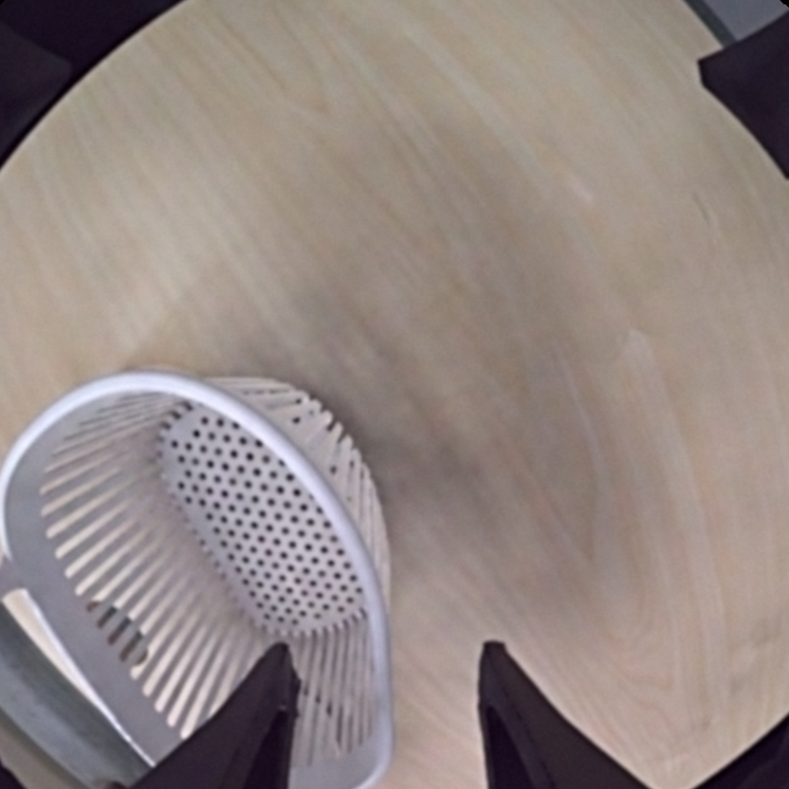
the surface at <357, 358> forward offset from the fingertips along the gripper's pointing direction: 3.7 in
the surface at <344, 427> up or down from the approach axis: up
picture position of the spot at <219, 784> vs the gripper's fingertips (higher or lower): lower
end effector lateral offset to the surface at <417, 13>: right 0.6 in
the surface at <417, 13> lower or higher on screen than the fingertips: higher
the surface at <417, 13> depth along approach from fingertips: 4.9 in
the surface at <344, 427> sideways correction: left 0.6 in
